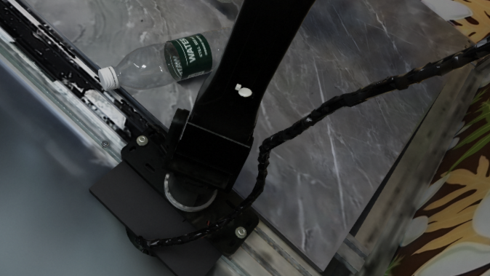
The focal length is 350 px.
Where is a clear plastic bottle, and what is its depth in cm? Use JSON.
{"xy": [145, 60], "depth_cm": 49.2}
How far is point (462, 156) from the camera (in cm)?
63.5
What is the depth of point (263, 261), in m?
0.48
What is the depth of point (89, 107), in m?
0.51
